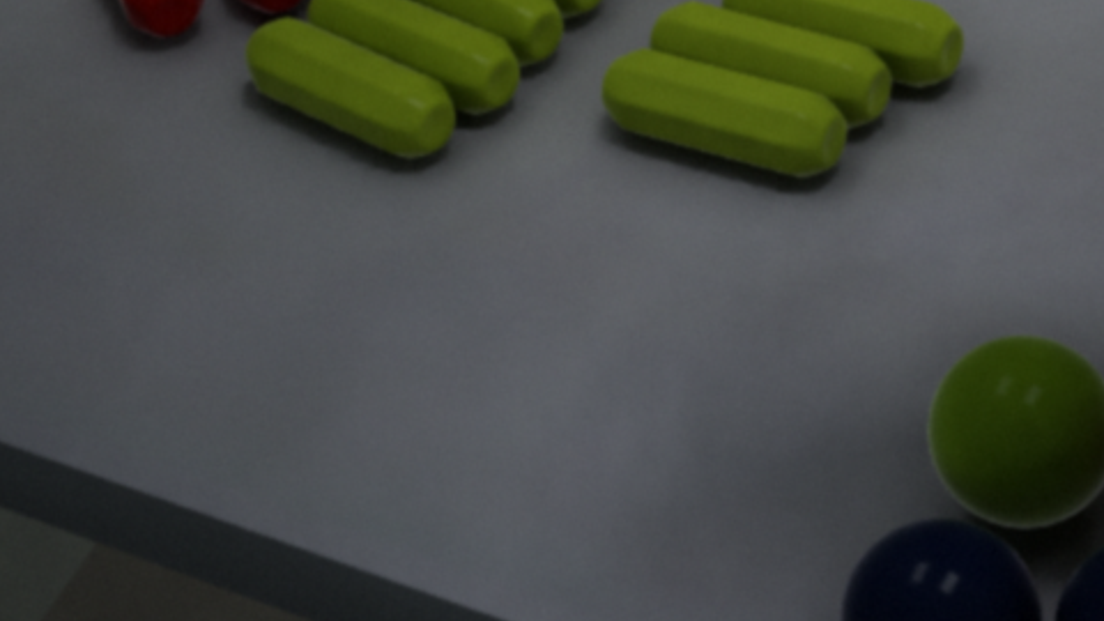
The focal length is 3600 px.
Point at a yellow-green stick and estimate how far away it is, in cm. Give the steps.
Pixel: (663, 97)
Edge pixels: (602, 78), (843, 144)
Span in pixels = √((843 - 602)² + (144 - 78)²) = 250 px
Actual span ≈ 5.3 cm
Depth = focal length × actual span / span in pixels = 3600 × 5.3 / 250 = 76.3 cm
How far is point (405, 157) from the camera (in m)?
0.748
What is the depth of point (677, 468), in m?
0.664
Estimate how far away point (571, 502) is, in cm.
66.0
